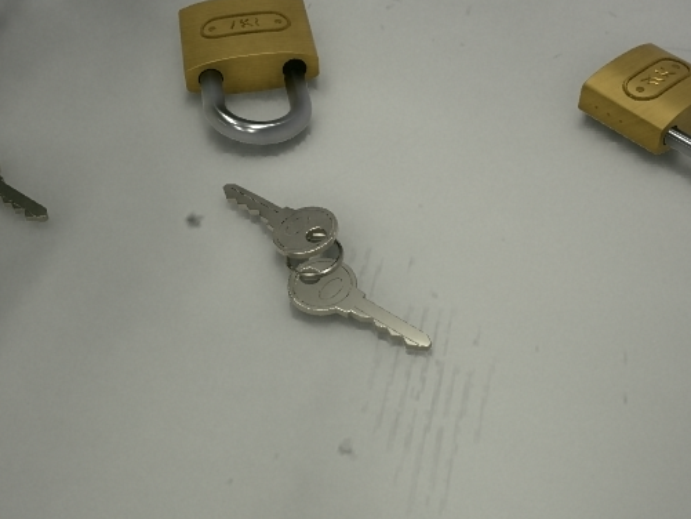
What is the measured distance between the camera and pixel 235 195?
0.239m

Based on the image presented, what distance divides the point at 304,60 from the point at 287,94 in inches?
0.43

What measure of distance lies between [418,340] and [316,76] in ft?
0.320

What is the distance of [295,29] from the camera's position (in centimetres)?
27.4

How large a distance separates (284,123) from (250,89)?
0.025m

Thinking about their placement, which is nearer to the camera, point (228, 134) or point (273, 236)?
point (273, 236)

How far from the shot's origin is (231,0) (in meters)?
0.282

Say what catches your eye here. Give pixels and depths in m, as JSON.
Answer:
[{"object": "silver keys", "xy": [282, 222], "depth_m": 0.229}, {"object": "brass padlock", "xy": [654, 86], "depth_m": 0.249}]

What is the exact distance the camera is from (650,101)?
0.245 meters

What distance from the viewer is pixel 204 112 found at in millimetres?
256

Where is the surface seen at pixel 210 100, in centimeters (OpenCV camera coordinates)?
(-3.6, -4.2, 25.6)

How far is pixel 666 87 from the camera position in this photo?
0.811 feet

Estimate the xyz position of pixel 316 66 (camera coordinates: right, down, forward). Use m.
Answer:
(-0.008, -0.053, 0.270)

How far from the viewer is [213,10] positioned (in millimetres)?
280

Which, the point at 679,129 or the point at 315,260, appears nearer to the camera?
the point at 315,260

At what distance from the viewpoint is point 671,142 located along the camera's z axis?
24.3 centimetres

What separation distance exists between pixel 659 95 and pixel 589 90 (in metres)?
0.018
